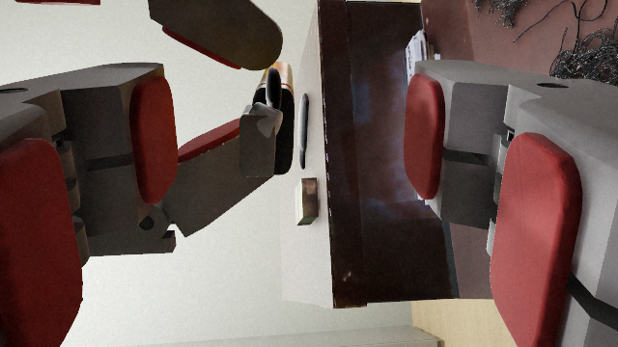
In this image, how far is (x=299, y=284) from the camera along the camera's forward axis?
0.95 meters

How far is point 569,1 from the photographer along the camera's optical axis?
40.4 centimetres

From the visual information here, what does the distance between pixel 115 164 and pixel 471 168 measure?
0.08m

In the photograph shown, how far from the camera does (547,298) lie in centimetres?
6.2

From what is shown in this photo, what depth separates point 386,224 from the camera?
63.8 cm

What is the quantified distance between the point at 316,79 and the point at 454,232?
300mm

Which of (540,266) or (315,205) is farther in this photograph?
(315,205)

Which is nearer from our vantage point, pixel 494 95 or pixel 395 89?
pixel 494 95

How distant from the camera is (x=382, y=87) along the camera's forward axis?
2.255 ft

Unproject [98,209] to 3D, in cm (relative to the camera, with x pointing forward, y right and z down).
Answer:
(10.9, -4.8, 0.8)

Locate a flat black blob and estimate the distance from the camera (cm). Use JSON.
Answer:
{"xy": [302, 112], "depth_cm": 80.9}

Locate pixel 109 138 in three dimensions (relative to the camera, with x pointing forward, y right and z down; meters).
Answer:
(0.106, -0.044, -0.008)

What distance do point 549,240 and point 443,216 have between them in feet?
0.18

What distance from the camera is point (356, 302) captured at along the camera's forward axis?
608 millimetres

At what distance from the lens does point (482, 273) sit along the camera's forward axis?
0.56 meters

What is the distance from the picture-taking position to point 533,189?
0.216 ft

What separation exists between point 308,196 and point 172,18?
1.835 feet

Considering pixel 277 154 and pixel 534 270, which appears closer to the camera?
pixel 534 270
